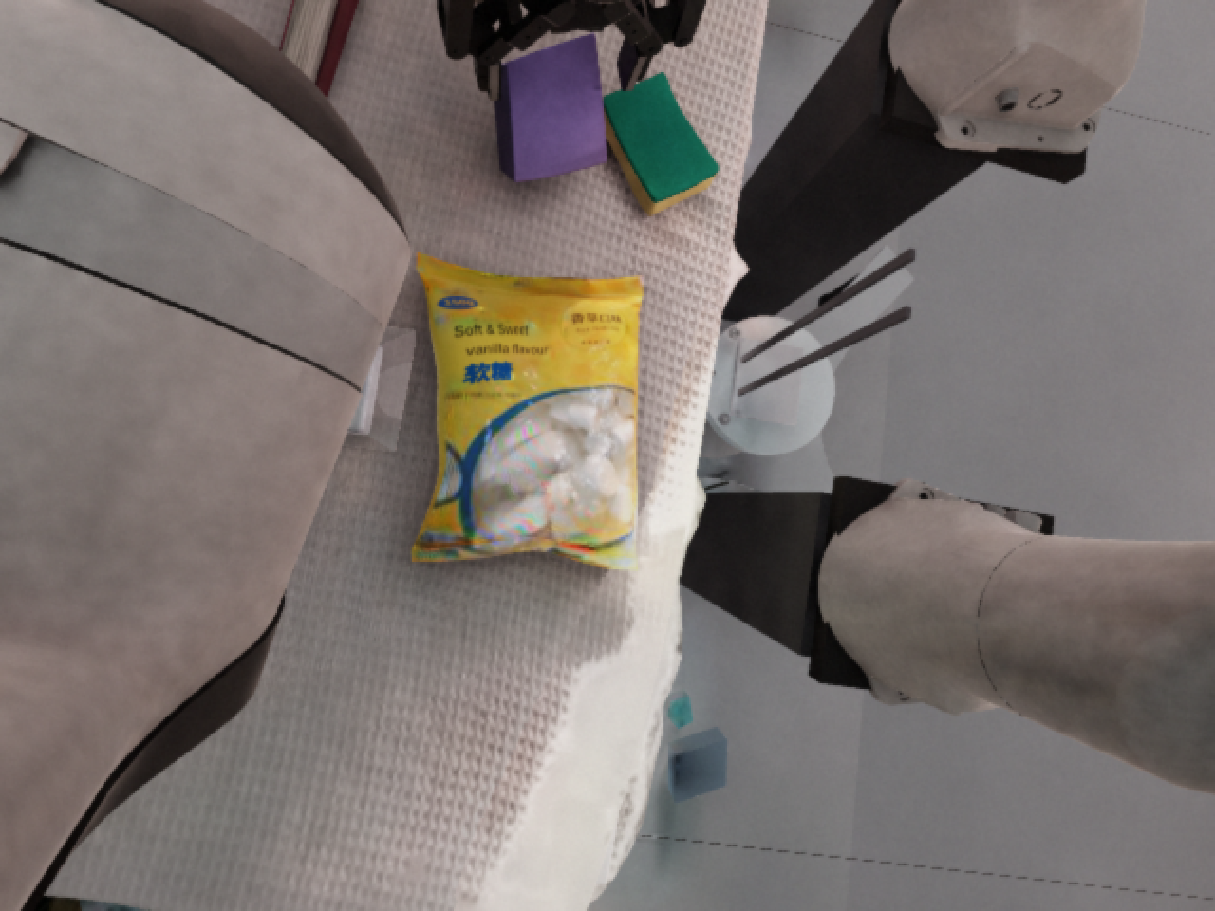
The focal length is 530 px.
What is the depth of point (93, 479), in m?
0.097
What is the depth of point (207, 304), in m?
0.104
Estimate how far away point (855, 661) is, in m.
0.431
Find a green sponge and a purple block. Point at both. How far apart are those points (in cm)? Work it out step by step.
Green sponge: pixel (669, 158), depth ≈ 42.6 cm
Purple block: pixel (547, 130), depth ≈ 36.8 cm
Gap in the image plane ≈ 9.3 cm
Depth gap = 42.6 - 36.8 = 5.8 cm
Straight-line distance = √(gap in the image plane² + depth gap²) = √(9.3² + 5.8²) = 11.0 cm
